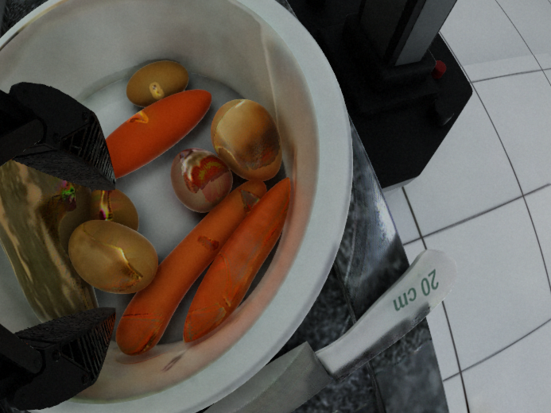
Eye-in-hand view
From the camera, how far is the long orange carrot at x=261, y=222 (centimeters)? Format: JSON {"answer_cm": 20.0}
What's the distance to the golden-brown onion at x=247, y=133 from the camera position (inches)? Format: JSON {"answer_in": 7.7}
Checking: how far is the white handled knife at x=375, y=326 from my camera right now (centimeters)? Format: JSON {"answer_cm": 18.4}
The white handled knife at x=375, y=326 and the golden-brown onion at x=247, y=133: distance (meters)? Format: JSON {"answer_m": 0.131}
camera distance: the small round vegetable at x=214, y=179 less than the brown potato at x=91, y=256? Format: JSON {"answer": false}
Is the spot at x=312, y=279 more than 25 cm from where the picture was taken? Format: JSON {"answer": false}
